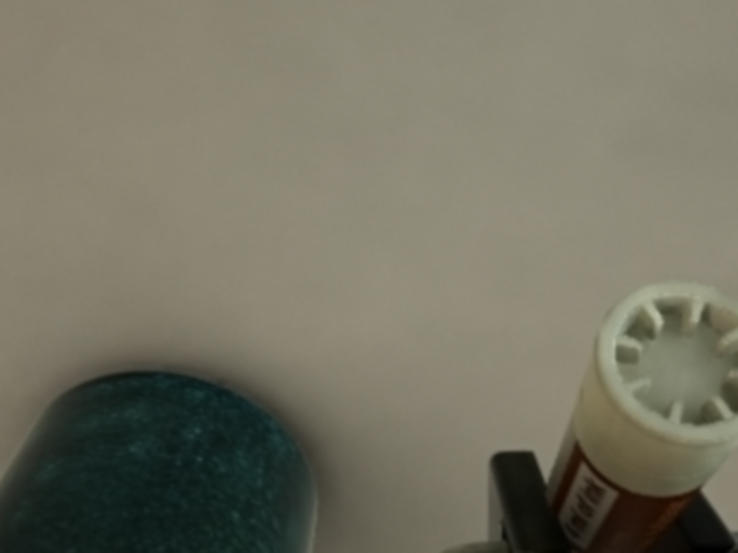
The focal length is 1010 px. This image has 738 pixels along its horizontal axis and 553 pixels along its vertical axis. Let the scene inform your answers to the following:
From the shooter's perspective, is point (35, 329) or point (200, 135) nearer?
point (200, 135)

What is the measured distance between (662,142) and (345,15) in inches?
3.42

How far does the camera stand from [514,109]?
257 millimetres

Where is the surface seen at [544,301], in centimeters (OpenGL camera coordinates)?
(5.0, -0.7, -28.5)

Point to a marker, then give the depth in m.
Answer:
(711, 355), 0.111 m

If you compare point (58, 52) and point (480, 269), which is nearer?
point (58, 52)

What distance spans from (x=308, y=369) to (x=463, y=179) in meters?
0.08

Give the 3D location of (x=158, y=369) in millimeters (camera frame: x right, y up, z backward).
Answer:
(-65, -29, -311)

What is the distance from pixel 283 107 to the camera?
26.2cm

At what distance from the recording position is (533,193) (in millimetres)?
268

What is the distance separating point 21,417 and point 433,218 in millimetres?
152

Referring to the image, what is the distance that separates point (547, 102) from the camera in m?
0.26

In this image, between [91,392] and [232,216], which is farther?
[91,392]

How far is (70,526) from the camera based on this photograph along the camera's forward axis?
0.25 meters

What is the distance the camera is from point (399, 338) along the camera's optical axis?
0.30 meters

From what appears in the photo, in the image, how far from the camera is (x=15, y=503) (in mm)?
264

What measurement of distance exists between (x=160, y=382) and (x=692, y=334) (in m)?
0.21

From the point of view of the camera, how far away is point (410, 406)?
0.31 m
